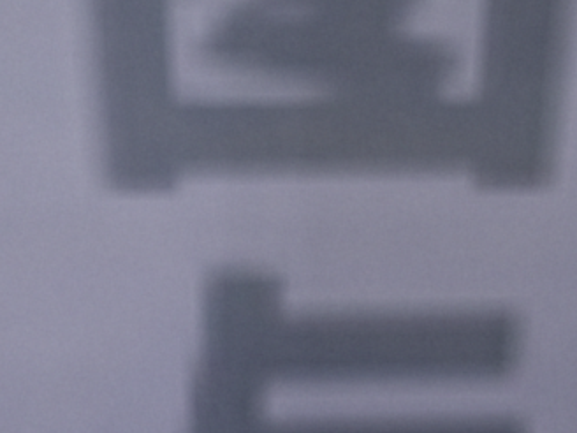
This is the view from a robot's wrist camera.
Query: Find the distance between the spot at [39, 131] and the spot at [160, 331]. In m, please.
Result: 0.008 m
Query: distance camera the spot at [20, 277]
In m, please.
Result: 0.029 m
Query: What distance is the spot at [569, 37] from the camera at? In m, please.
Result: 0.026 m
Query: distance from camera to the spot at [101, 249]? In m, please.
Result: 0.029 m
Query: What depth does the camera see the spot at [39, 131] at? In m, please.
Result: 0.027 m
